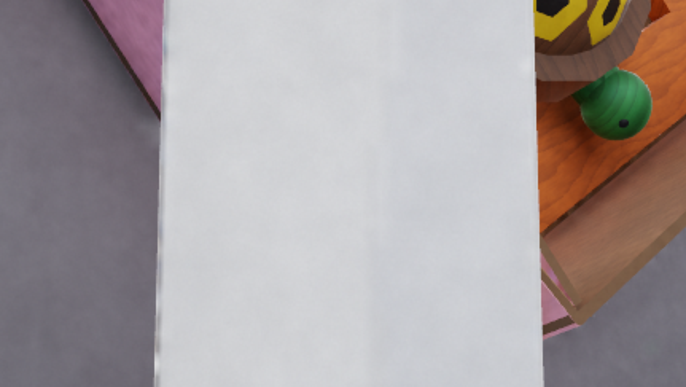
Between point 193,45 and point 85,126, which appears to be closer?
point 193,45

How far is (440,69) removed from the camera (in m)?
0.144

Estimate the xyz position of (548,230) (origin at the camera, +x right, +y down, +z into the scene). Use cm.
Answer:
(5.8, 1.0, 37.8)

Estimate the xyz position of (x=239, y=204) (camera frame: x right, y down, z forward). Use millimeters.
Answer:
(-11, 1, 142)

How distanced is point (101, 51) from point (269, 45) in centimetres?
17.9

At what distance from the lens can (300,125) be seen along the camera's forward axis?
144 millimetres

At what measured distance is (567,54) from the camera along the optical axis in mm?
361

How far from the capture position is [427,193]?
5.57 inches

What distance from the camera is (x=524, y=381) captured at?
137 mm

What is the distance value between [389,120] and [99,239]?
0.553 ft

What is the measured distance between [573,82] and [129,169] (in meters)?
0.123

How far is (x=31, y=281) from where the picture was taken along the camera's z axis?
0.288 m

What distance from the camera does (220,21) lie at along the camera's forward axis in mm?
146

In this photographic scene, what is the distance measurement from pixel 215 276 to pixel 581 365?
247 mm

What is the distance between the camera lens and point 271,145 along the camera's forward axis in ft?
0.470

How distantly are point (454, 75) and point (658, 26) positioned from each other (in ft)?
0.981

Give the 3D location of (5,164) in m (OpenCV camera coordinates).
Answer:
(-0.072, -0.006, 0.294)

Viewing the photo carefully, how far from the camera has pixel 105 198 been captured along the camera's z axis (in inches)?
12.00

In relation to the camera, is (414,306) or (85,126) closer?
(414,306)
